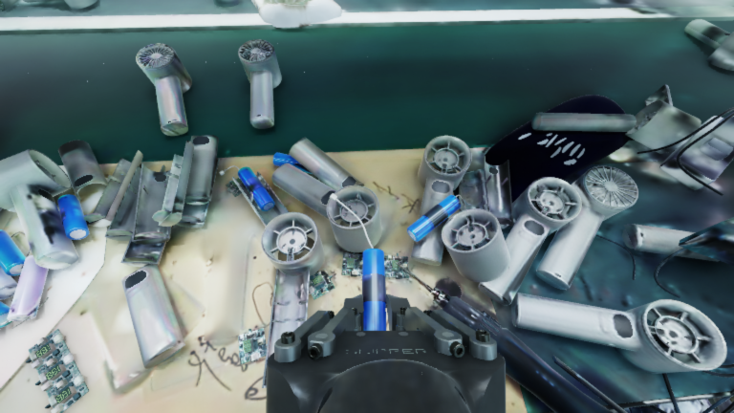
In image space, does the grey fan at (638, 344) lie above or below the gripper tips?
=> The grey fan at (638, 344) appears below the gripper tips in the photo.
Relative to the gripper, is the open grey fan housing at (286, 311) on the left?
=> yes
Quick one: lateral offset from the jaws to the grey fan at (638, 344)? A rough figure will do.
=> Roughly 24 cm to the right.
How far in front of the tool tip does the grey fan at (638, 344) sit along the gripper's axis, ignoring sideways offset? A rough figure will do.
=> About 2 cm.
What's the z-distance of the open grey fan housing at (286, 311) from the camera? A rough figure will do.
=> Approximately 27 cm.
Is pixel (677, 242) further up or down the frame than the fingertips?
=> In the frame, pixel (677, 242) appears further up.
